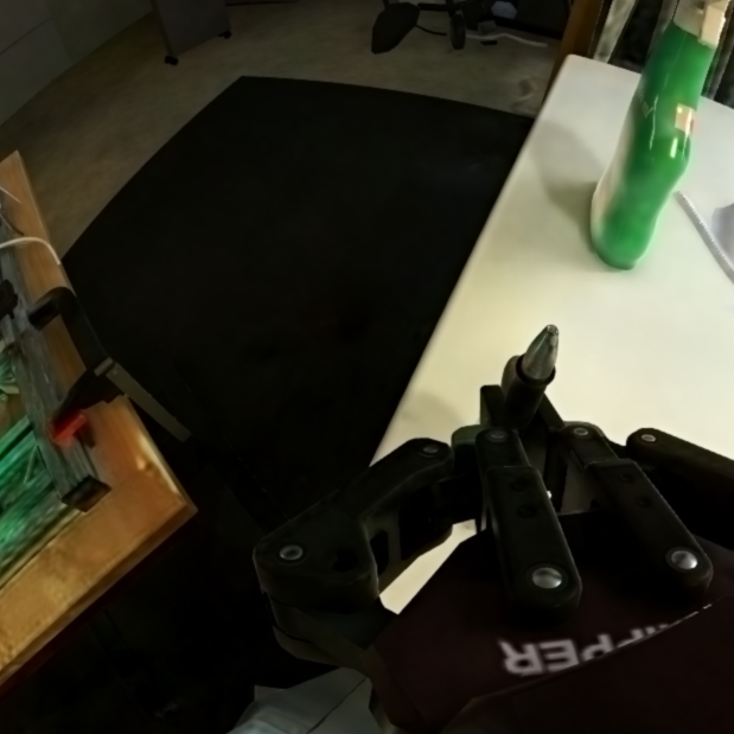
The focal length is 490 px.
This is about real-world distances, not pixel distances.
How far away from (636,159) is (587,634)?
0.327 m

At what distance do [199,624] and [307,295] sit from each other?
3.433 ft

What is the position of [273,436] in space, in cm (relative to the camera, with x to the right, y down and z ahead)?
(-26.6, 19.6, 135.1)

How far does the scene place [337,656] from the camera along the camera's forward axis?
79mm

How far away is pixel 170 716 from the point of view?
3.111ft

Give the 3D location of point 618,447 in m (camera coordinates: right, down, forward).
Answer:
(0.069, 0.022, 0.121)

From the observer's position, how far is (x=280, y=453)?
1.324m

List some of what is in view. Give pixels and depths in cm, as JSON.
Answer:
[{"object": "green spray bottle", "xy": [676, 90], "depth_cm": 24.1}, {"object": "black pen", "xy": [543, 359], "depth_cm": 11.5}]

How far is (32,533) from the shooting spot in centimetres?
37.0

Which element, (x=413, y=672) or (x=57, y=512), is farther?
(x=57, y=512)

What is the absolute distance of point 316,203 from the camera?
179.4 cm

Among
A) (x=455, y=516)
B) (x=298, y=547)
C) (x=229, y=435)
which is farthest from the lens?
(x=229, y=435)

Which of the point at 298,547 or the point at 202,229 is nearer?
the point at 298,547

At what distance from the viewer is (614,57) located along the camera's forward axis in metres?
0.570

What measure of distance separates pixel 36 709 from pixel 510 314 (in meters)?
1.709

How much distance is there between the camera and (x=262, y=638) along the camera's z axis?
3.561 feet

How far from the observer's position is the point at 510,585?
0.069 metres

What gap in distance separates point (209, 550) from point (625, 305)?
1.205 metres
